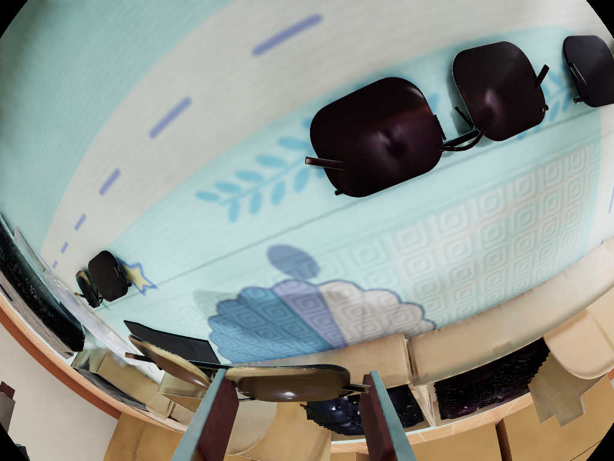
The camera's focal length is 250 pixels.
Does pixel (301, 398) appear closer to the camera than pixel (425, 449) in this picture?
Yes.
How far off is pixel (148, 448) from whoever took this picture? No need to be exact.
Roughly 38 in.
Pixel (460, 323): more than 9 in from the lens or not?
No.
Please determine how far apart pixel (148, 448) and pixel (443, 147) are. No need to be exact.
Roughly 81 in.
Pixel (408, 119): less than 8 in from camera?
Yes.
Estimate the distance that separates pixel (523, 108) and pixel (425, 449). No need to be exact.
Roughly 41 in.
In this picture, how far from the camera is pixel (523, 108)? No need to be exact.
Roughly 3 in.
How far is pixel (443, 147) from where the picture was taken? No need to be exact.
Roughly 3 in.
